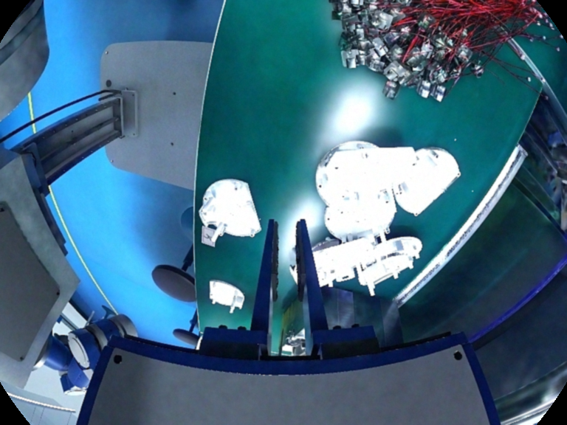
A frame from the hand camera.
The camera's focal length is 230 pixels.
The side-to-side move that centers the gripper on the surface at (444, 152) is 0.165 m right.
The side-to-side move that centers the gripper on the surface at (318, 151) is 0.032 m right.
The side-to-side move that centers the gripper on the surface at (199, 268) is 0.147 m left.
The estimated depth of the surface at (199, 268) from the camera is 0.367 m.
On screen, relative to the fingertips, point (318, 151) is higher.
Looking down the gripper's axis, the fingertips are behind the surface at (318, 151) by 0.086 m.
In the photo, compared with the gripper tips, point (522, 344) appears lower.
